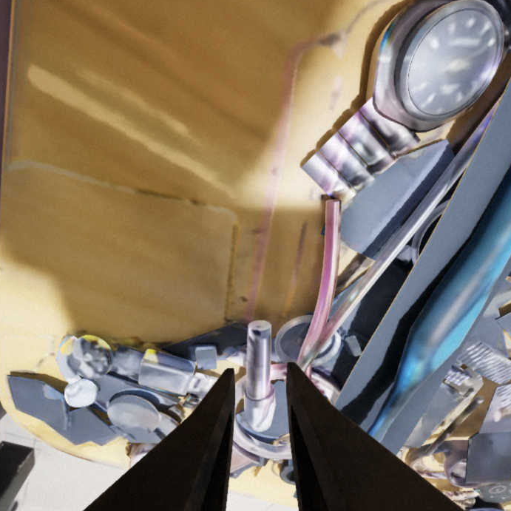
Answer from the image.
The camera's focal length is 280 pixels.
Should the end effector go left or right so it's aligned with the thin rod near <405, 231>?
Right.

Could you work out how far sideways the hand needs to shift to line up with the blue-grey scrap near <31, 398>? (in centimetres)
Left by 11.6 cm.

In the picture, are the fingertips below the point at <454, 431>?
No.

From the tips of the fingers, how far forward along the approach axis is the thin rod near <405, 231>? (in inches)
0.3 in.

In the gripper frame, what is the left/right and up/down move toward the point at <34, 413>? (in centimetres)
Left by 11.9 cm, down by 4.5 cm.

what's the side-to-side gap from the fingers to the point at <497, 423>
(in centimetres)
Right by 13.1 cm.

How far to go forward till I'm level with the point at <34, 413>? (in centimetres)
2.6 cm.

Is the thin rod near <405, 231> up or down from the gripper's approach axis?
Up.

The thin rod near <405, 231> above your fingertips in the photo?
Yes.

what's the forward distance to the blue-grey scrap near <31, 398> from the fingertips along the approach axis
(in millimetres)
25 mm.

